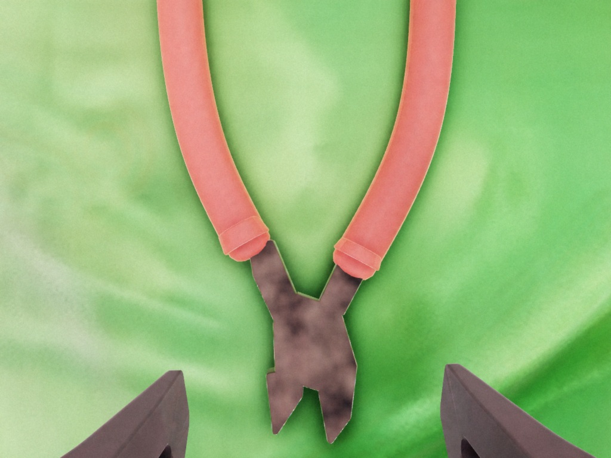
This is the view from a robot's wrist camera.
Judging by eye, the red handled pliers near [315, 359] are 0.183 meters from the camera.
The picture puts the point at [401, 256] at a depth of 0.193 meters.
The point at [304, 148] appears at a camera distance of 0.195 meters.
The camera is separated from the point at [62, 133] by 0.190 meters.
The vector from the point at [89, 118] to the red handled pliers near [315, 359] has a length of 0.119 meters.
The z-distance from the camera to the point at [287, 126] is 0.195 meters.
